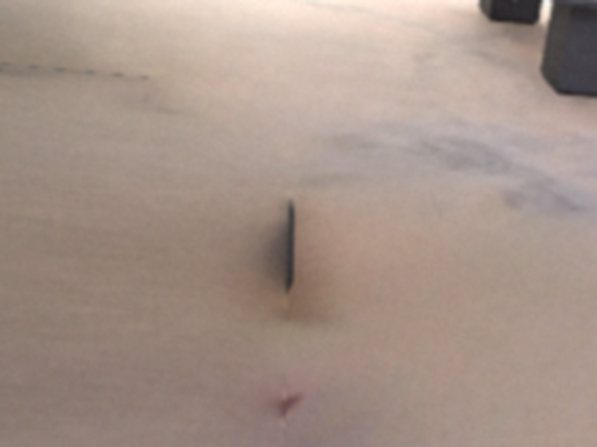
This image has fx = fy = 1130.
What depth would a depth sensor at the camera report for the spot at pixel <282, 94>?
2.02 metres
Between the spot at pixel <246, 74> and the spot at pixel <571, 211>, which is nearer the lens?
the spot at pixel <571, 211>
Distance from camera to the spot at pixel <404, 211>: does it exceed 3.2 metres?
nope
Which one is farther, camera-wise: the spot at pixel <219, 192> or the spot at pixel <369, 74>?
the spot at pixel <369, 74>
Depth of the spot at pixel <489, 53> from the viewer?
2.46 metres
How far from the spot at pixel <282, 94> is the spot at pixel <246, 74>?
0.12 metres
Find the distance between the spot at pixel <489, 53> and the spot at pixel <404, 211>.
0.98 metres
